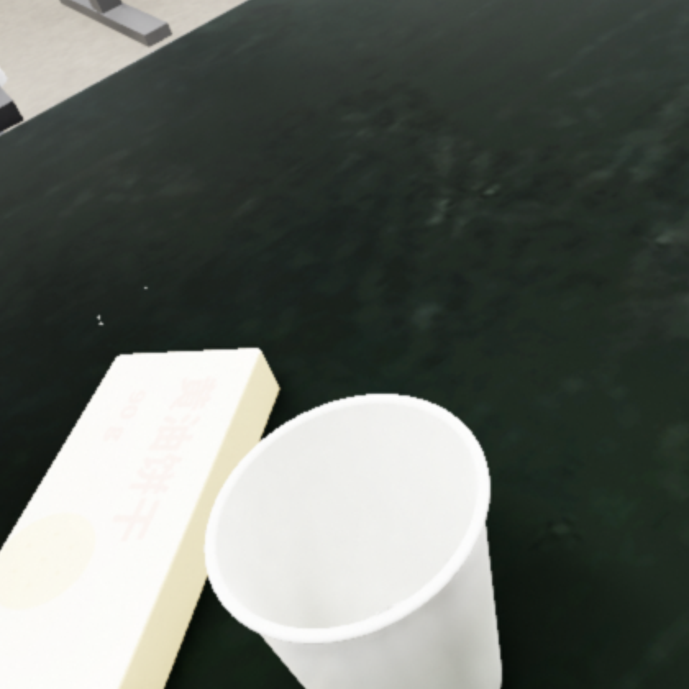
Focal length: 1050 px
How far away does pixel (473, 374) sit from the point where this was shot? Around 412 millimeters.
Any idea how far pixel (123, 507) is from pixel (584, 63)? Around 342 millimeters.
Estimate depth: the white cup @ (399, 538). Around 327 millimeters.
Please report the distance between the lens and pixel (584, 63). Around 556 millimeters.
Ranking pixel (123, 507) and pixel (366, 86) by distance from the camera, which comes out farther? Pixel (366, 86).
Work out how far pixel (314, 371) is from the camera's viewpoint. Around 442 millimeters.
